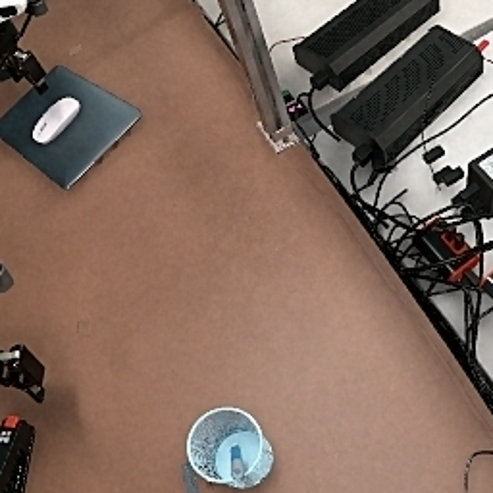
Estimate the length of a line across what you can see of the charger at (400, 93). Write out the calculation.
Physical size ≈ 12.2 cm
Edges: (381, 71), (429, 125)
Apparent size = √((429 - 381)² + (125 - 71)²) = 72 px
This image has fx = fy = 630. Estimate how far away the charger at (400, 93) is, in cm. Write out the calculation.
Depth = focal length · physical size / apparent size = 630 · 12.2 / 72 = 106.8 cm
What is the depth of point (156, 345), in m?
0.928
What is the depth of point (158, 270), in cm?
100.0
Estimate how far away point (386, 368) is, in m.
0.807
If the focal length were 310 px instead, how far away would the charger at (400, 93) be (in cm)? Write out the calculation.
Depth = focal length · physical size / apparent size = 310 · 12.2 / 72 = 52.5 cm
